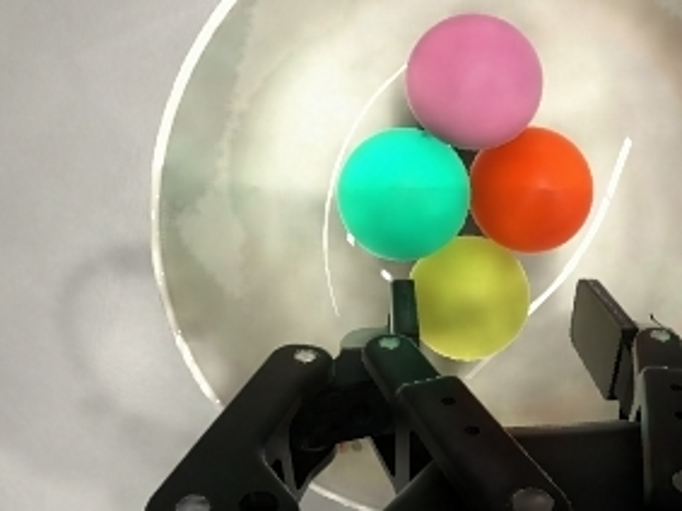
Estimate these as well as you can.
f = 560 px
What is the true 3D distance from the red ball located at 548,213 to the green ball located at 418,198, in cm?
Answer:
About 3.7 cm.
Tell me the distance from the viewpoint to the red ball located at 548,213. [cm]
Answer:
About 14.8 cm.
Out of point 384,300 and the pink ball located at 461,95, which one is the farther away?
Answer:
Point 384,300.
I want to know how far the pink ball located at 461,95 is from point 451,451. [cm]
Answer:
About 8.9 cm.
